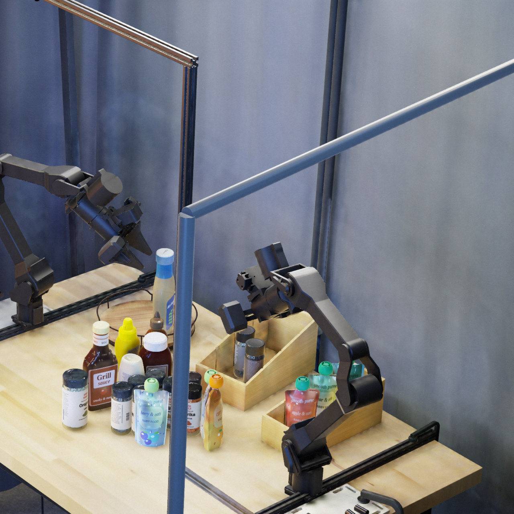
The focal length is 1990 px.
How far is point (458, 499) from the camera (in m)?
4.652
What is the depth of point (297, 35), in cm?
462.3
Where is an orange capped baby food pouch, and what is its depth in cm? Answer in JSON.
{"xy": [215, 404], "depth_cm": 421.2}
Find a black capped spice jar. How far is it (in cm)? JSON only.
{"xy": [74, 421], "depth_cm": 428.2}
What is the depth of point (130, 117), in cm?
512.5
